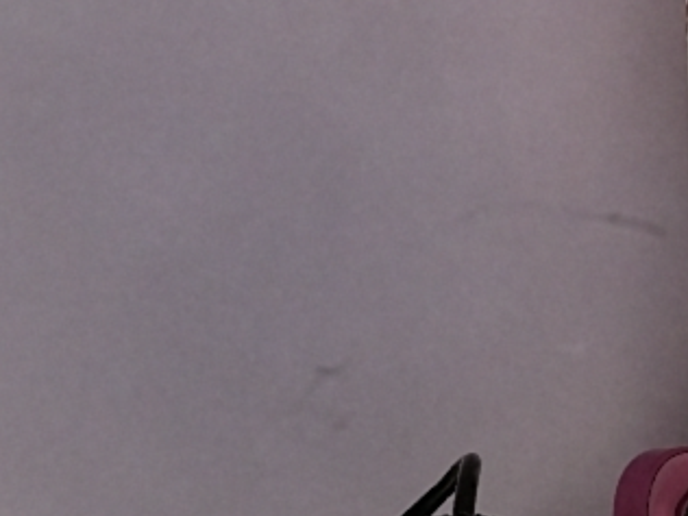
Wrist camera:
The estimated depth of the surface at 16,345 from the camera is 79 centimeters.
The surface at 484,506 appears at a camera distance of 78 centimeters.
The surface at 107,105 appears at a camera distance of 80 centimeters.
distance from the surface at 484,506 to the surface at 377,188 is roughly 20 centimeters
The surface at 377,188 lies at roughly 79 centimeters from the camera.
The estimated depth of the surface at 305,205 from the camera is 79 centimeters.
